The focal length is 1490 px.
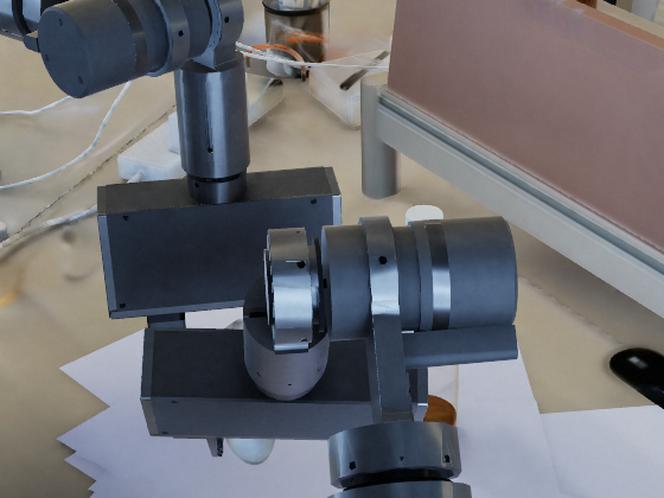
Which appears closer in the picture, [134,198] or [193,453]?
[134,198]

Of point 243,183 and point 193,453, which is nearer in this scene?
point 243,183

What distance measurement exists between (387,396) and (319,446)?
59.4 cm

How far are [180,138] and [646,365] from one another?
0.581 meters

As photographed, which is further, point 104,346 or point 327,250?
point 104,346

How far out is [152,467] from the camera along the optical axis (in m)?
1.260

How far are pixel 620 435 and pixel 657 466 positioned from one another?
0.162ft

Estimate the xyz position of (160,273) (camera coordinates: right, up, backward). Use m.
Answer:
(-0.117, -0.017, -1.021)

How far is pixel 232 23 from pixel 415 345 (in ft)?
0.999

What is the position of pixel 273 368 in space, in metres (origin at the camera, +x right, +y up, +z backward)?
(-0.031, -0.063, -0.786)

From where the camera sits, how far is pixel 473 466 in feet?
4.108

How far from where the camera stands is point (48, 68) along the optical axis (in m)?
0.911

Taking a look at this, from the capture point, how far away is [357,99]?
1.824 meters

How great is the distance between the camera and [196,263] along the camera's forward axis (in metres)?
1.021

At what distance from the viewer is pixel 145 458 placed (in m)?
1.272

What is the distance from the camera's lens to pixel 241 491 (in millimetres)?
1230

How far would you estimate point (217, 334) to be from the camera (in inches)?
33.95
